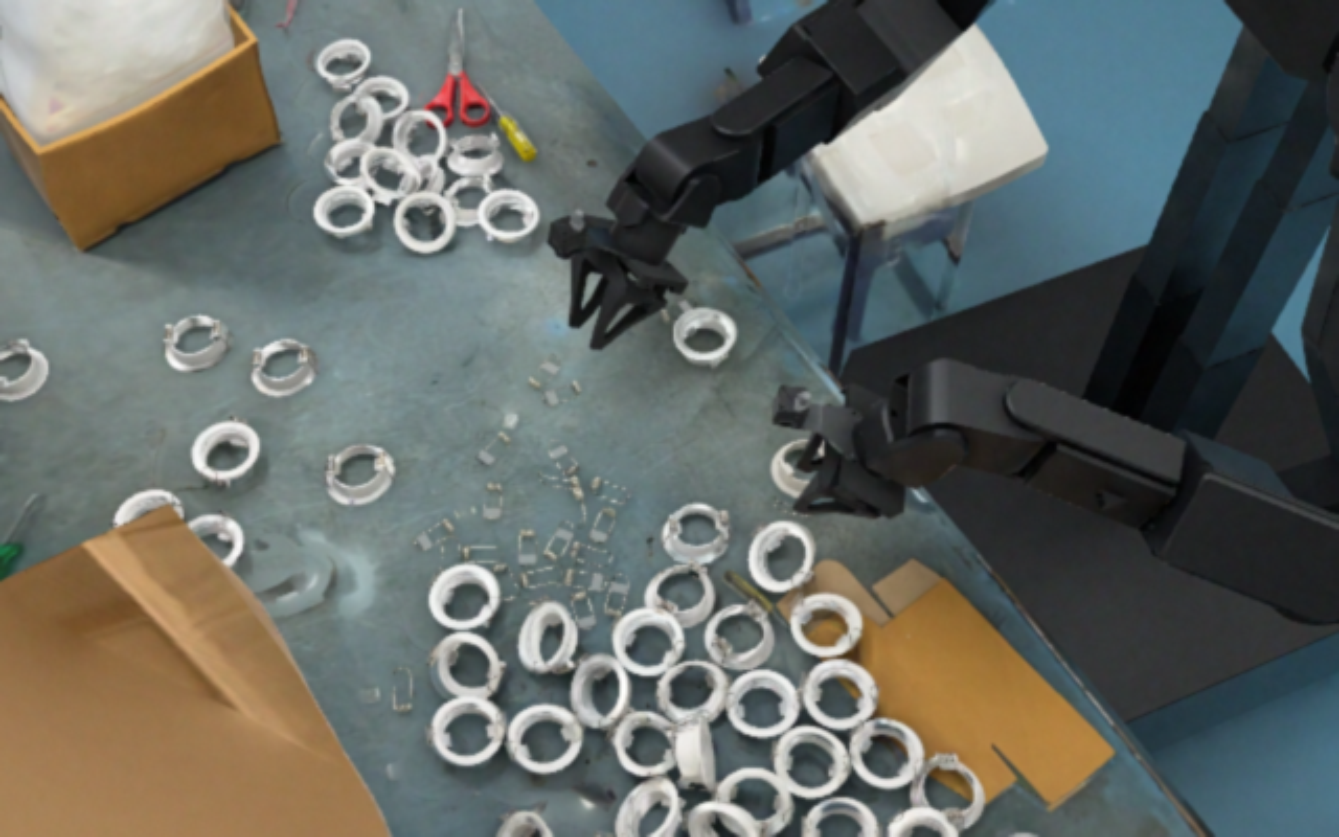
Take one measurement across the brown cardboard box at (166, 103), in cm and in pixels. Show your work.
Physical size ≈ 25.2 cm
Edge pixels: (29, 178), (259, 54)
Size in the image = √((259 − 29)² + (178 − 54)²) = 261 px
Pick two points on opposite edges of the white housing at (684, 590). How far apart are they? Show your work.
Physical size ≈ 5.7 cm
Edge pixels: (658, 575), (713, 607)
Size in the image = √((713 − 658)² + (607 − 575)²) = 64 px
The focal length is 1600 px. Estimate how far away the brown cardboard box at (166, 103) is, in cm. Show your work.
Distance from the camera = focal length × physical size ÷ size in the image = 1600 × 25.2 ÷ 261 = 154.5 cm
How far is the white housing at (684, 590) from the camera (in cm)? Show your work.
Distance from the camera = focal length × physical size ÷ size in the image = 1600 × 5.7 ÷ 64 = 142.5 cm
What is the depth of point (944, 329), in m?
2.196
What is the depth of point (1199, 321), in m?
1.718
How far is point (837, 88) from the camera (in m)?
1.509
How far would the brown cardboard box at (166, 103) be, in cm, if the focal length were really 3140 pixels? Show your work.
Distance from the camera = focal length × physical size ÷ size in the image = 3140 × 25.2 ÷ 261 = 303.2 cm
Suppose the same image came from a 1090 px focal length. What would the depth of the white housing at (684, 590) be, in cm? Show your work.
Distance from the camera = focal length × physical size ÷ size in the image = 1090 × 5.7 ÷ 64 = 97.1 cm
